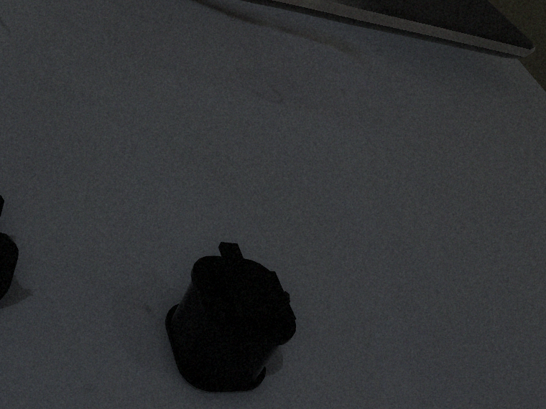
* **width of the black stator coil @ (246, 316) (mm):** 27
